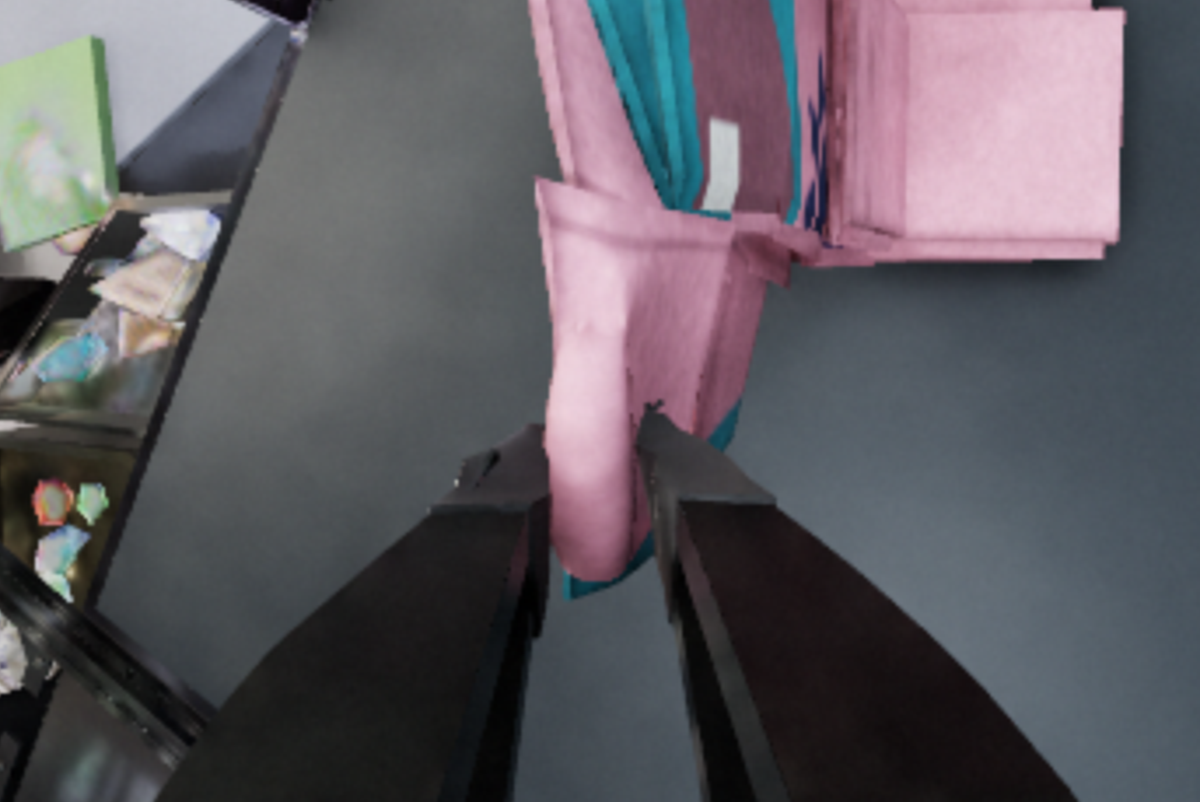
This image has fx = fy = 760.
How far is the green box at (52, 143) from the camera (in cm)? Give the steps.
Actual size ≈ 26.4 cm
Edges: (29, 56), (76, 230)
Size in pixels = √((76 − 29)² + (230 − 56)²) = 180 px
Distance = focal length × actual size ÷ size in pixels = 760 × 26.4 ÷ 180 = 111.5 cm
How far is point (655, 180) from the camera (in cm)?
14.4
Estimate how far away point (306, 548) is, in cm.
42.7
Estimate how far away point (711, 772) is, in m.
0.086
